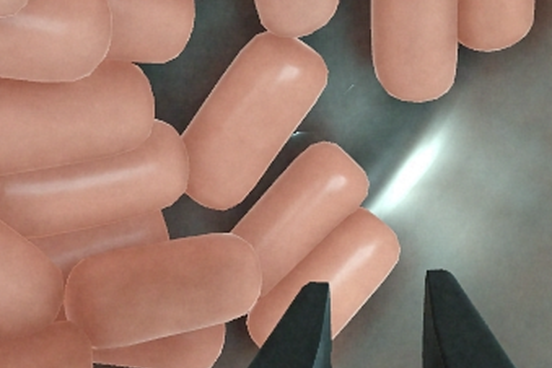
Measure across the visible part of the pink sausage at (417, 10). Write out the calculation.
True span ≈ 1.8 cm
Endpoints: (371, 10), (457, 10)
Span in the image = 457 − 371 = 86 px
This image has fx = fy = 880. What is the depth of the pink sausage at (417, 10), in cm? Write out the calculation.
Distance from the camera = focal length × true span / span in the image = 880 × 1.8 / 86 = 18.4 cm
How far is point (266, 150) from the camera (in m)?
0.181
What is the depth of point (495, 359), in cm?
8.5
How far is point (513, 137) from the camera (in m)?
0.207
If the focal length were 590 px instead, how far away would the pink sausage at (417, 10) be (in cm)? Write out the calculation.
Distance from the camera = focal length × true span / span in the image = 590 × 1.8 / 86 = 12.3 cm
